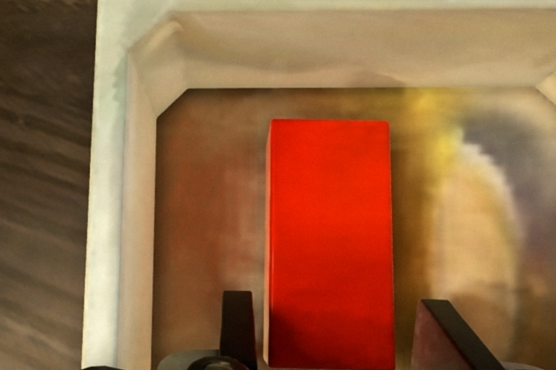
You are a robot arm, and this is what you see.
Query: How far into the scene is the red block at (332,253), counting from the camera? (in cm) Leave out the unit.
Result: 16.4
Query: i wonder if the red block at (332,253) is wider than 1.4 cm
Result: Yep.
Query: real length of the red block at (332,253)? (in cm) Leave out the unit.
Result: 5.9
